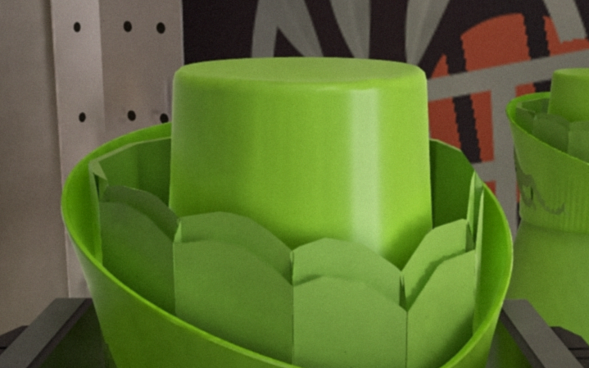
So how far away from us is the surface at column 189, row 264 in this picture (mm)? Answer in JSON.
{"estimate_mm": 125}
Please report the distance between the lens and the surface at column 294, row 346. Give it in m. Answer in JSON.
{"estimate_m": 0.124}
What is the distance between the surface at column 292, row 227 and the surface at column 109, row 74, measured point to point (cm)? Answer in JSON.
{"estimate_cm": 49.3}
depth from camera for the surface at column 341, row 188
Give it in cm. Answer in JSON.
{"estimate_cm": 12.7}
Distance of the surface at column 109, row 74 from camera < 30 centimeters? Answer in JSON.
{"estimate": false}
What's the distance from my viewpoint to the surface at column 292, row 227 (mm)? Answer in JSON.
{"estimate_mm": 127}
